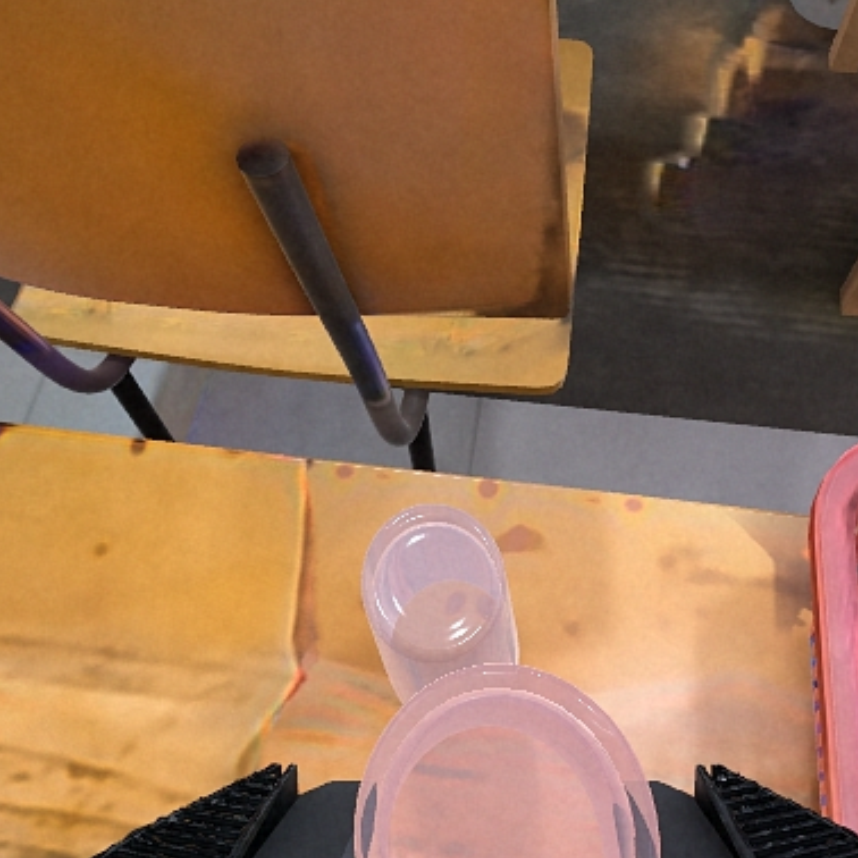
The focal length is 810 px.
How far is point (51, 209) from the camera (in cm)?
31.6
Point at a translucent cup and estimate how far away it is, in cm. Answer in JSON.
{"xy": [568, 843], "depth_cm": 13.0}
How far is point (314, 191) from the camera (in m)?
0.31
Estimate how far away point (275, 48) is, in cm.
25.4
